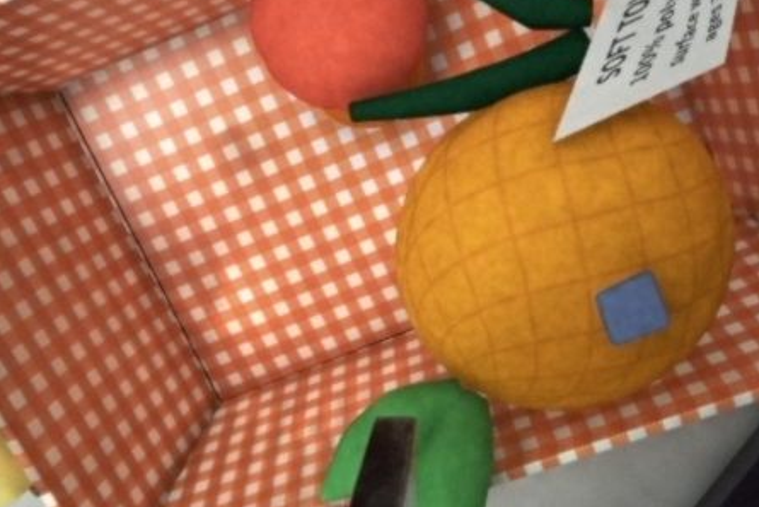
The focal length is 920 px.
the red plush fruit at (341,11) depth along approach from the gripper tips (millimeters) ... 107
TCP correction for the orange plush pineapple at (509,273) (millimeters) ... left: 24, then up: 12
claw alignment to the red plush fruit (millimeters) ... left: 69, then up: 74
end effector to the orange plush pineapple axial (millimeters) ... 67
